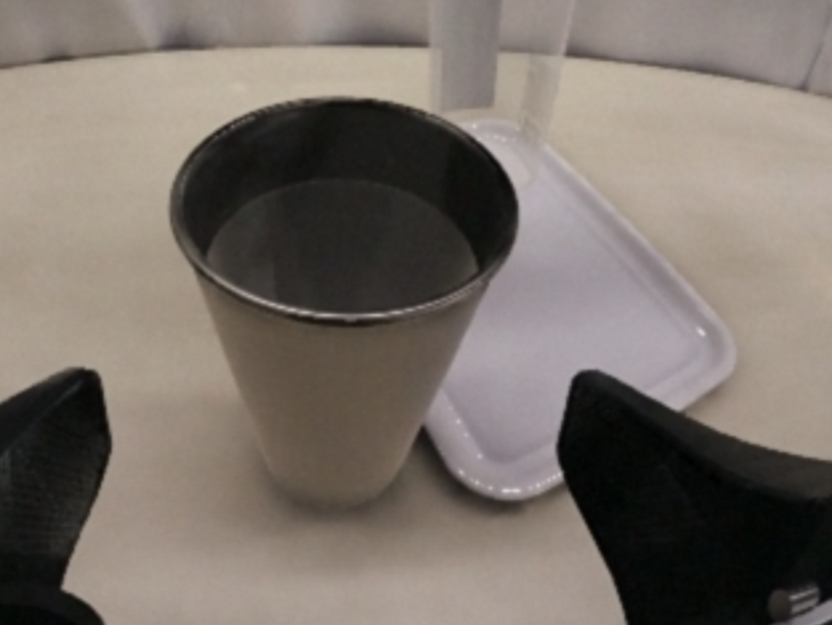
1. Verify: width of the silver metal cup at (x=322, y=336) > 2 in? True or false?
True.
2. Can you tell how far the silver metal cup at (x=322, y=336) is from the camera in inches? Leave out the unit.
5
